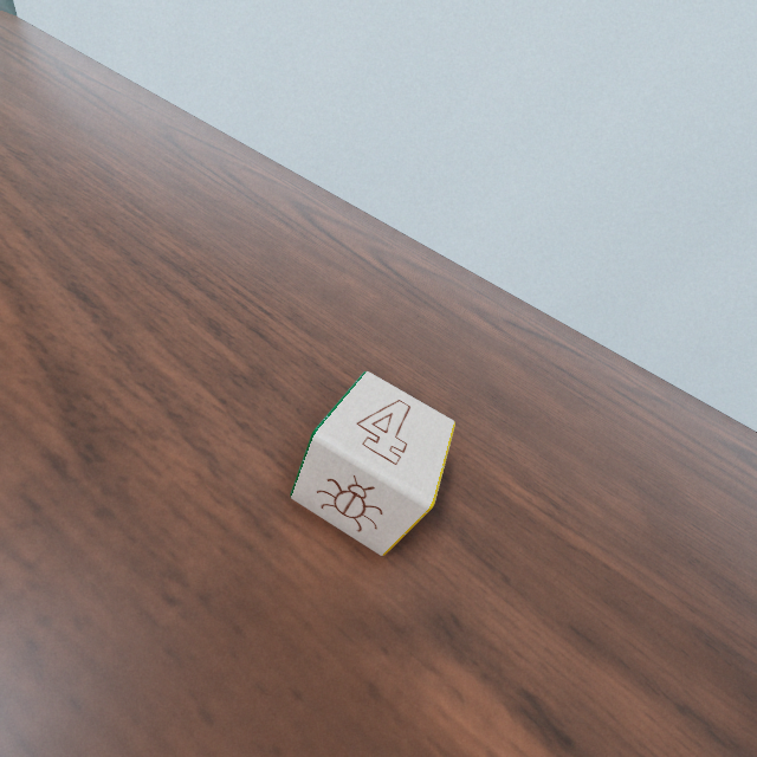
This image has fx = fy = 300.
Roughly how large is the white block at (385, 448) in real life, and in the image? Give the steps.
Actual size: about 4.0 cm
Edges: (336, 527), (417, 399)
Apparent size = sqrt((417 - 336)^2 + (527 - 399)^2) = 151 px
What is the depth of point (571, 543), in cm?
10.7
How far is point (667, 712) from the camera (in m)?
0.077
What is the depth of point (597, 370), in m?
0.253
